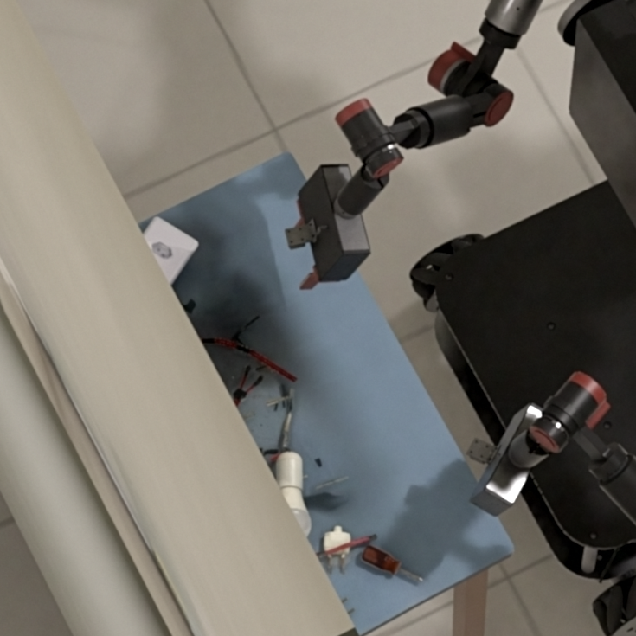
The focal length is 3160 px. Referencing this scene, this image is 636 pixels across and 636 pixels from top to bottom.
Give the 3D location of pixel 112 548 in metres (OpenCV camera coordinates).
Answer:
(-0.178, 0.199, 2.727)

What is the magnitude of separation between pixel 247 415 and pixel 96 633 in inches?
20.22

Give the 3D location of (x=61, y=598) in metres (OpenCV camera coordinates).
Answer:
(-0.392, 0.429, 4.833)

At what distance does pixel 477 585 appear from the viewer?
4.61 m

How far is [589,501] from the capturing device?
4.92m

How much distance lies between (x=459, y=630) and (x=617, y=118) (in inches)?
40.34

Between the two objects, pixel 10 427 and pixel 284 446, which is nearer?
pixel 10 427

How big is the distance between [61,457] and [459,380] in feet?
7.88

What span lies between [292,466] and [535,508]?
0.78 metres

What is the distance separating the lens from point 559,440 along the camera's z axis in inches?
160.22

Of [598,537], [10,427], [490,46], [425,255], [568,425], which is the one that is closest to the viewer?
[10,427]

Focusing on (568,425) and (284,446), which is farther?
(284,446)

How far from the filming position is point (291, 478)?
14.525 ft

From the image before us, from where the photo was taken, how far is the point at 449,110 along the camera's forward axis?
14.252ft

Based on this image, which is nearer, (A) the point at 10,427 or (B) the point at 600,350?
(A) the point at 10,427

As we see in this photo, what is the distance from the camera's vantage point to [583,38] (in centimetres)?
415.5

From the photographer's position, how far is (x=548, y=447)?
4096mm

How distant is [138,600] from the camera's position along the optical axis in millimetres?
2714

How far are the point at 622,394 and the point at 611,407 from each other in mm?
29

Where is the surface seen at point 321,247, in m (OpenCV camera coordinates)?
(0.005, -0.097, 4.385)

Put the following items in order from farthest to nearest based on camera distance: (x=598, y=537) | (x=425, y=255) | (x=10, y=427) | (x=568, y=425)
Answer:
(x=425, y=255)
(x=598, y=537)
(x=568, y=425)
(x=10, y=427)

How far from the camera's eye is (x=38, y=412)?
2.83 meters

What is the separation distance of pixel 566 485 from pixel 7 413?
1.62 meters
